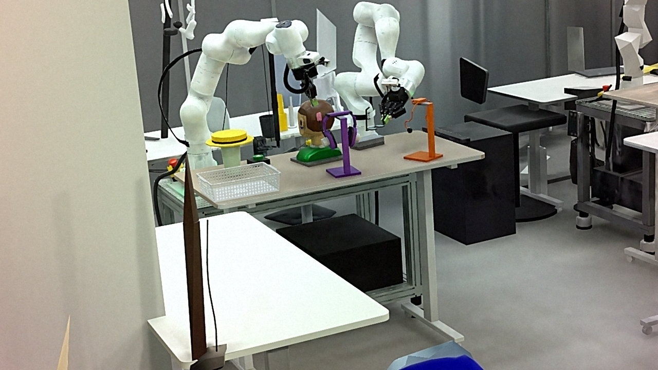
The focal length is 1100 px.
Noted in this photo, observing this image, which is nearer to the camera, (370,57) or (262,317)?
(262,317)

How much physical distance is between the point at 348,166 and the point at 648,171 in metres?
2.08

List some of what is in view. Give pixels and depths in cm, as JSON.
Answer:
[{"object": "purple stand", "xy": [336, 171], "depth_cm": 446.6}, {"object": "orange stand", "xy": [426, 157], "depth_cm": 458.6}, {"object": "headset", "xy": [351, 137], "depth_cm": 443.0}, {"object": "hat", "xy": [221, 140], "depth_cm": 449.8}, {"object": "white basket", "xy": [216, 193], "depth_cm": 419.0}, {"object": "grey case", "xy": [375, 140], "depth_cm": 487.6}]

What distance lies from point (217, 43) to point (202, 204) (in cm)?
68.9

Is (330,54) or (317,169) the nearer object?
(317,169)

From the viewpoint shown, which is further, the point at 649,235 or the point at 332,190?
the point at 649,235

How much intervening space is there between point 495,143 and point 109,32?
3.62 metres

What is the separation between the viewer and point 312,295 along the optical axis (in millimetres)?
3186

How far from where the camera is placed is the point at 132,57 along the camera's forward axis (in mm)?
2915

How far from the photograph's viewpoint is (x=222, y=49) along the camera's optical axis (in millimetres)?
4629

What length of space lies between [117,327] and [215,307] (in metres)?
0.28

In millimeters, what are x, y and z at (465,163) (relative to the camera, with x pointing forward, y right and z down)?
(6101, 759, -122)

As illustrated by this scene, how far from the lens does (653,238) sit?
585.9 centimetres

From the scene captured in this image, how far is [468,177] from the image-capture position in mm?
6128

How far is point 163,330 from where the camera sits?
118.44 inches

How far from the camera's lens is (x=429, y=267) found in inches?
194.66

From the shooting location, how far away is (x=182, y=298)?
323.8 centimetres

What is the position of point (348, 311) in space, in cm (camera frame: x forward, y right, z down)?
(304.8, 5.4, 35.1)
